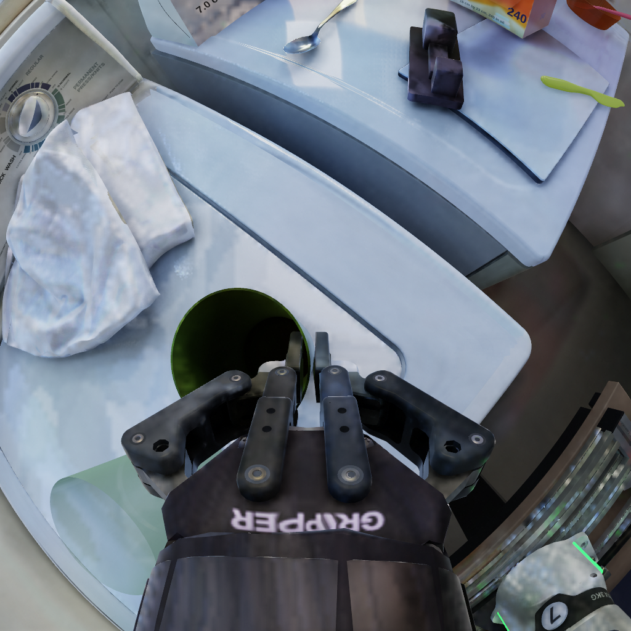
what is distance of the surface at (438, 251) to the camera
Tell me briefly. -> 39.8 cm, roughly.
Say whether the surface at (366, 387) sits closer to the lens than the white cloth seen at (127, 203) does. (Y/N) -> Y
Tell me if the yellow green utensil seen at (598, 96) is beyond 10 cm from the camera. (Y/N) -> Y
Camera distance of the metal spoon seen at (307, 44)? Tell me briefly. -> Roughly 29.2 cm from the viewpoint.
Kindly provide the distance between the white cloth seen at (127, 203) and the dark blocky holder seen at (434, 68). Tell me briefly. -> Somewhere around 32.5 cm.
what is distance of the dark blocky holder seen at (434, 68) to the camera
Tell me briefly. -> Close to 23.1 cm.
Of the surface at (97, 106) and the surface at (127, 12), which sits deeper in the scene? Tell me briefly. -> My answer is the surface at (127, 12).
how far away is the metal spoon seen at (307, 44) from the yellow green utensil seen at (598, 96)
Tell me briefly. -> That's roughly 39.5 cm.
